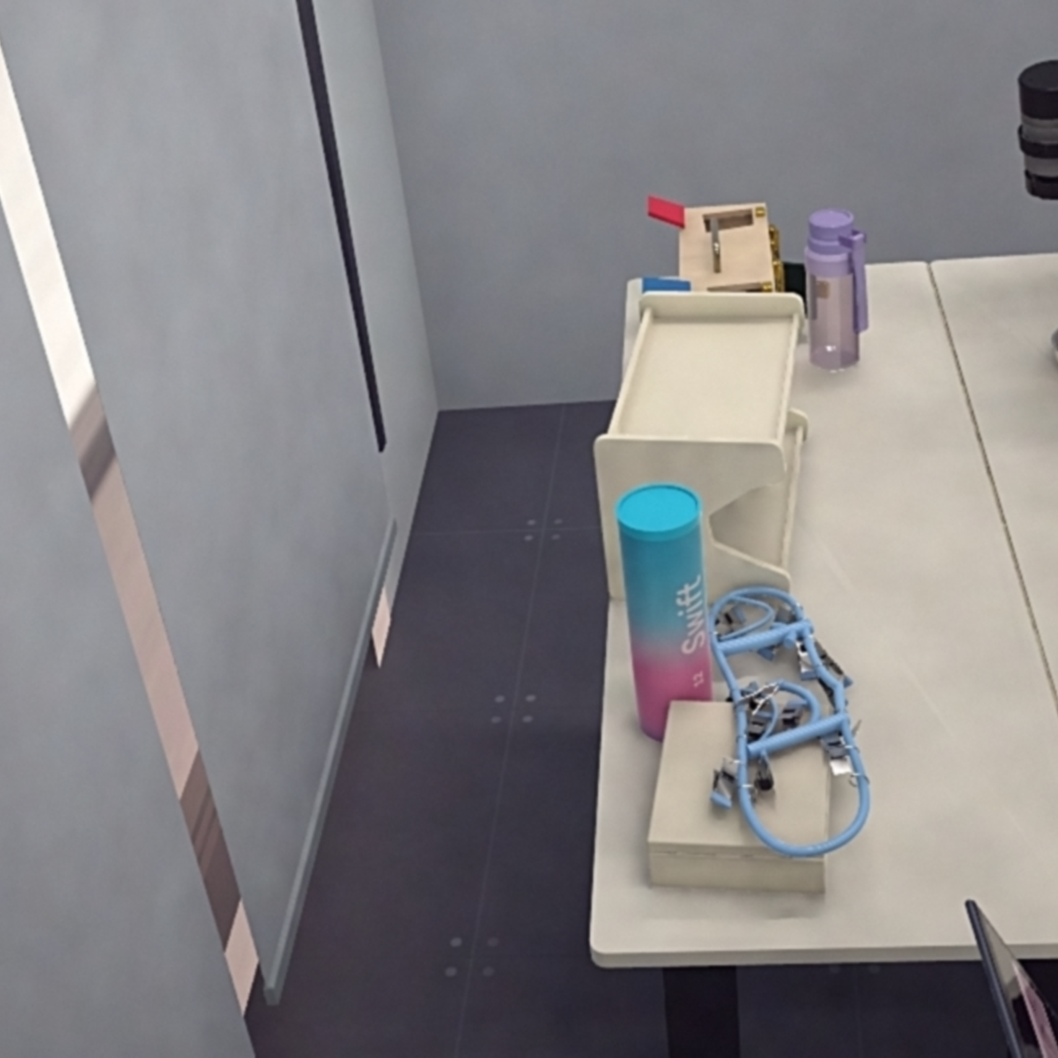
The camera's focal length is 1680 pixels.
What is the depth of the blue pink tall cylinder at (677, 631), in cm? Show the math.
Physical span ≈ 6.7 cm
Edges: (628, 635), (708, 629)
Apparent span = √((708 - 628)² + (635 - 629)²) = 80 px
Distance = focal length · physical span / apparent span = 1680 · 6.7 / 80 = 140.7 cm
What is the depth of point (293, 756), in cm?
202.5
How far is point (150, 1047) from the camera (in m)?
1.501
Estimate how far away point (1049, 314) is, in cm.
205.5
